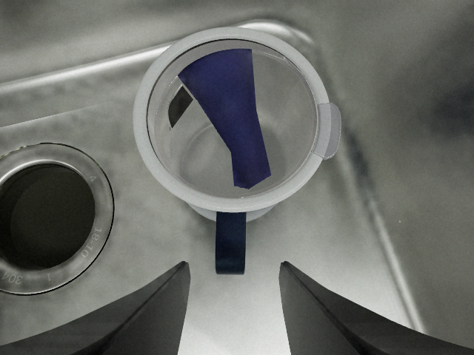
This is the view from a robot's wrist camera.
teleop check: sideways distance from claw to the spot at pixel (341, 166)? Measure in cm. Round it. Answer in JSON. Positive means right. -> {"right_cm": 9}
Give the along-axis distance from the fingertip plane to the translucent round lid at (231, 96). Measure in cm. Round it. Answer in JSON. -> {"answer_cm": 6}
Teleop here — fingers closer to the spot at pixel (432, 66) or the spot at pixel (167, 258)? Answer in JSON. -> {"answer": "spot at pixel (167, 258)"}
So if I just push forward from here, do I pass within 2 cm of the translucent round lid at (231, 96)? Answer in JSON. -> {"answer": false}
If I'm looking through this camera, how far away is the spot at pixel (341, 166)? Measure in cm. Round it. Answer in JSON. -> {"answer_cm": 24}
